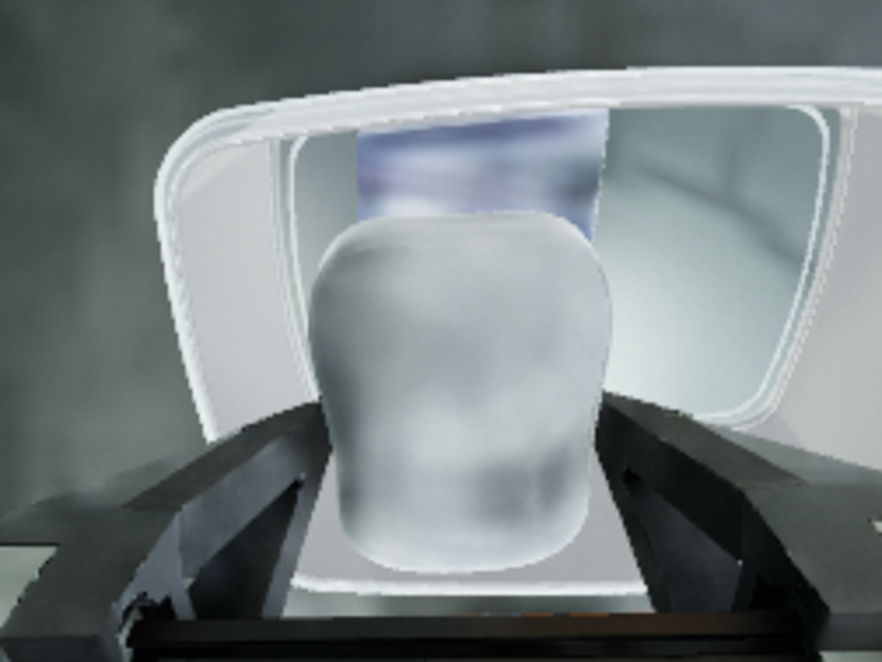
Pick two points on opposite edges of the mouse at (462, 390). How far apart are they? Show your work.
Real span ~ 5.6 cm
Edge pixels: (319, 390), (601, 390)
Span in pixels = 601 - 319 = 282 px
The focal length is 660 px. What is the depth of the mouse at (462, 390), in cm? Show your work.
Depth = focal length * real span / span in pixels = 660 * 5.6 / 282 = 13.1 cm
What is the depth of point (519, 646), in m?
0.080
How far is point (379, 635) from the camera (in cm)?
7.9
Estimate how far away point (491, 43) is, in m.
0.196
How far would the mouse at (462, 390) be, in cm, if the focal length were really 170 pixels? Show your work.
Depth = focal length * real span / span in pixels = 170 * 5.6 / 282 = 3.4 cm
